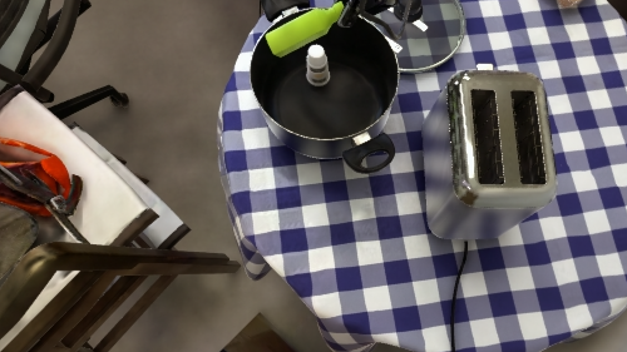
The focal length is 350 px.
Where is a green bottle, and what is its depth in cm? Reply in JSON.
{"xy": [301, 35], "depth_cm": 49.5}
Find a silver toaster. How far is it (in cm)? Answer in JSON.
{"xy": [469, 181], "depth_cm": 46.1}
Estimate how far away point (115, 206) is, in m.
0.767
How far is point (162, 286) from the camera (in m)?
0.920
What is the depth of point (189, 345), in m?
1.263
